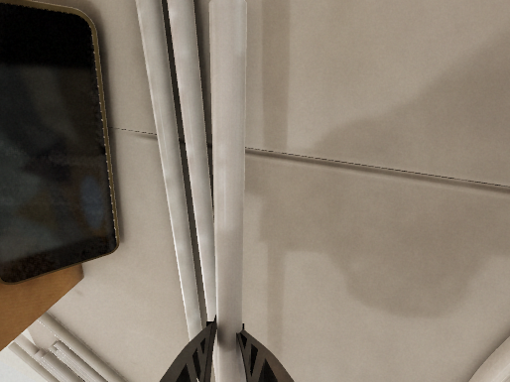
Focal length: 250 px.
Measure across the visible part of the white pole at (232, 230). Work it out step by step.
Physical span ≈ 1.2 cm
Opposite edges: (214, 230), (243, 230)
Span in the image = 243 - 214 = 29 px
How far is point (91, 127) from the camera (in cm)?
15.8
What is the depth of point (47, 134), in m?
0.146
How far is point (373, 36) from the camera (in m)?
0.104
